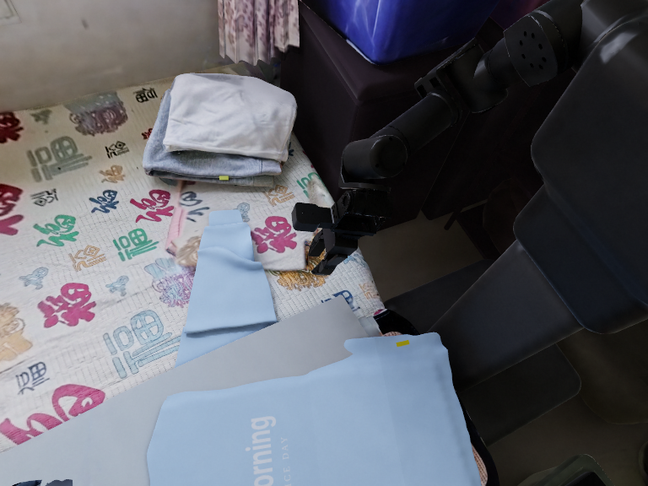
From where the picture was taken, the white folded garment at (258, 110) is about 1.207 metres away.
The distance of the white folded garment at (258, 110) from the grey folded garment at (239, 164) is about 0.165 metres.
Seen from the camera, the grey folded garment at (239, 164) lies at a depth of 1.187 metres.
